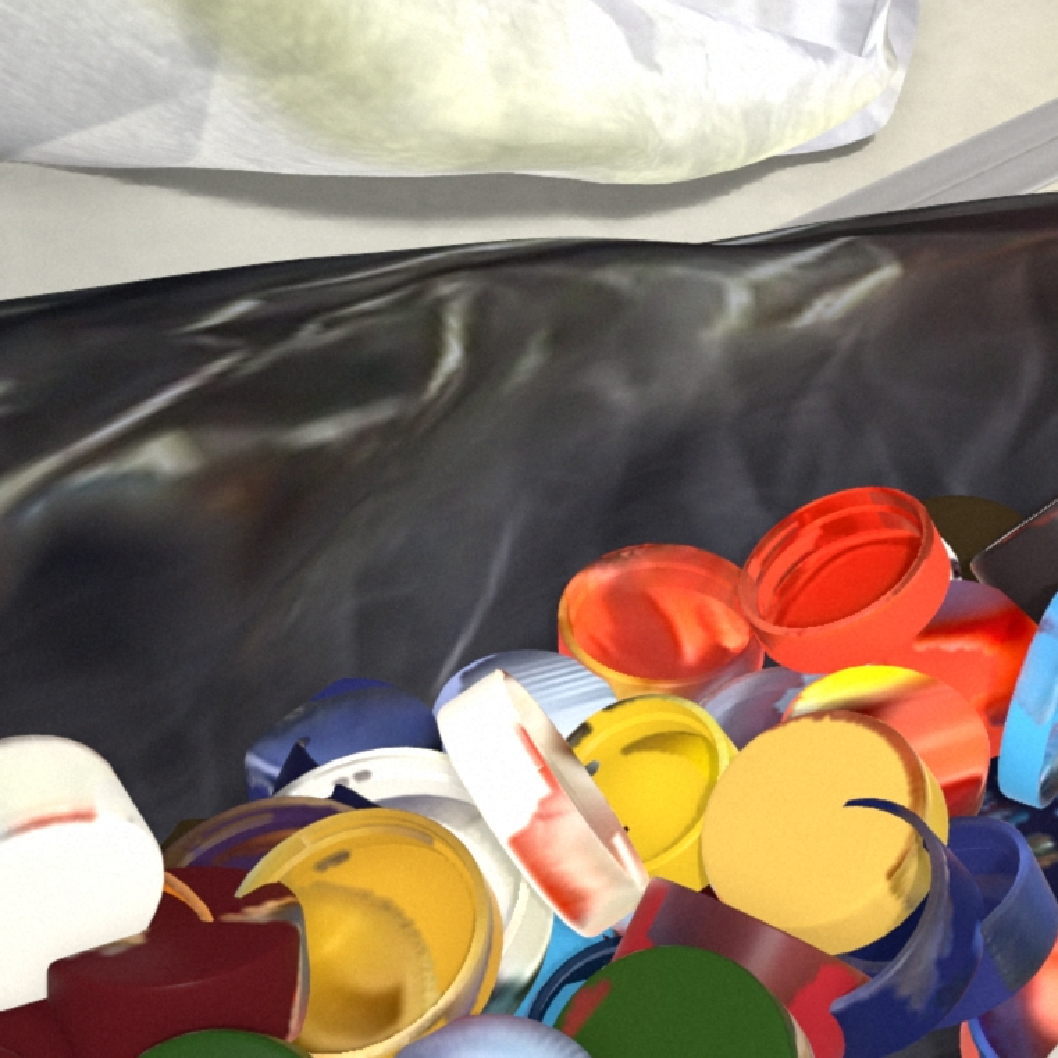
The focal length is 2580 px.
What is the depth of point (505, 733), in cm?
28.4
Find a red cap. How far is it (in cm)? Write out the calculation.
Position in the image: (825, 583)
Edges: (750, 628), (938, 534)
Size in pixels = sqrt((938 - 750)^2 + (628 - 534)^2) = 210 px
Real size: about 2.7 cm
Distance = focal length * real size / size in pixels = 2580 * 2.7 / 210 = 33.2 cm
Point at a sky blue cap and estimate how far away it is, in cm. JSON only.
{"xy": [1028, 743], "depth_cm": 31.3}
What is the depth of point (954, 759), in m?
0.314
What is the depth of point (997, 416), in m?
0.357
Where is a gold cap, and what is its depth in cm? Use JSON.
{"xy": [380, 991], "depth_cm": 27.6}
